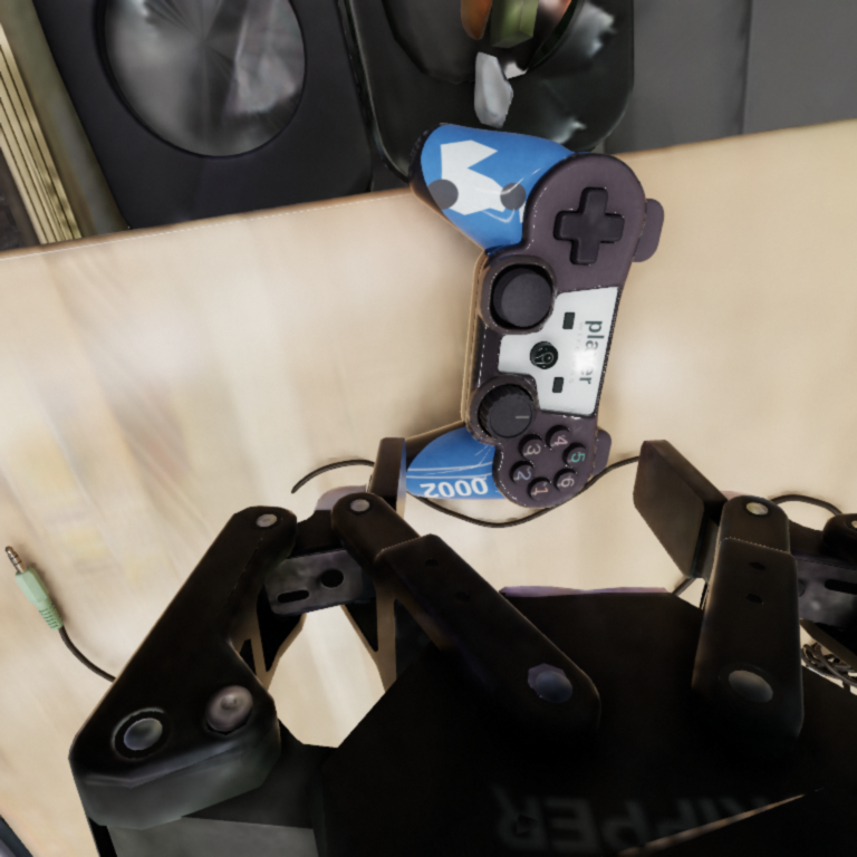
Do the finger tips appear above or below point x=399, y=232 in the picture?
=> below
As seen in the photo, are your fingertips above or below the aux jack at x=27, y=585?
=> above
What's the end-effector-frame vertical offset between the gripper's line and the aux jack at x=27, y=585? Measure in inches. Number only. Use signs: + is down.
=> 3.8
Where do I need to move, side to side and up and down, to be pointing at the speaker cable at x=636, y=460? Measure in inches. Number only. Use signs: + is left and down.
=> -3.2, 2.1
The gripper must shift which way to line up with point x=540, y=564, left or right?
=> right
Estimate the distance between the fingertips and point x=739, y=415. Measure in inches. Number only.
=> 7.1
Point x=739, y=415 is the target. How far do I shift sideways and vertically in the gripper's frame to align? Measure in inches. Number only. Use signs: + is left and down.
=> -5.4, 1.3
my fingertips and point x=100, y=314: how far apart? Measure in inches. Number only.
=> 7.1
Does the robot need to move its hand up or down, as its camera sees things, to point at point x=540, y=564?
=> down
